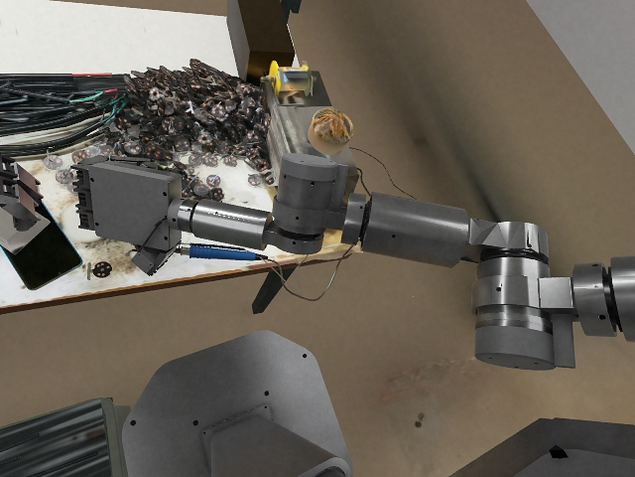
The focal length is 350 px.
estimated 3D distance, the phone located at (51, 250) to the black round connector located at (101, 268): 0.07 m
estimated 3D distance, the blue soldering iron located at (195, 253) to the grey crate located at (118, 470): 0.64 m
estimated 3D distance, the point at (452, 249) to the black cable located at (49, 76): 0.69 m
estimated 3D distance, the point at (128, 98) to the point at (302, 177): 0.47 m
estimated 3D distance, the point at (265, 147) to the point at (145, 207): 0.30 m
